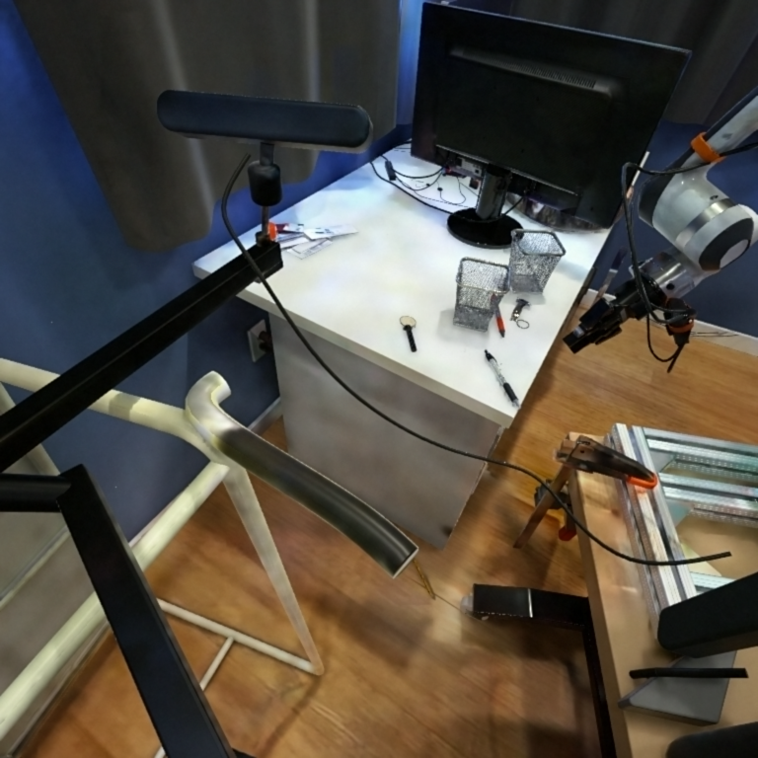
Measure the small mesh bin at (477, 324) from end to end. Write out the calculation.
Real span: about 13.5 cm
Endpoints: (471, 329), (487, 260)
Span in the image = sqrt((487 - 471)^2 + (329 - 260)^2) = 71 px
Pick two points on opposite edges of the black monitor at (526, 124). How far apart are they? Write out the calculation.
Real span: about 54.8 cm
Endpoints: (414, 103), (648, 147)
Span in the image = sqrt((648 - 414)^2 + (147 - 103)^2) = 238 px
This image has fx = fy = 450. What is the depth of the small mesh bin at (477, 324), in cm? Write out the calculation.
Depth = focal length * real span / span in the image = 450 * 13.5 / 71 = 85.6 cm
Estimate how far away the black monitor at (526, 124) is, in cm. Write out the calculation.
Depth = focal length * real span / span in the image = 450 * 54.8 / 238 = 103.6 cm
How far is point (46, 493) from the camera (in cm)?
25.9
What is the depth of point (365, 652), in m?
1.13
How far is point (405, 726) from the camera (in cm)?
103.4
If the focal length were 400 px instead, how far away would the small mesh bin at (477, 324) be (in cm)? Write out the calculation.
Depth = focal length * real span / span in the image = 400 * 13.5 / 71 = 76.1 cm
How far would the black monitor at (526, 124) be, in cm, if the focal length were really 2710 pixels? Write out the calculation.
Depth = focal length * real span / span in the image = 2710 * 54.8 / 238 = 624.0 cm
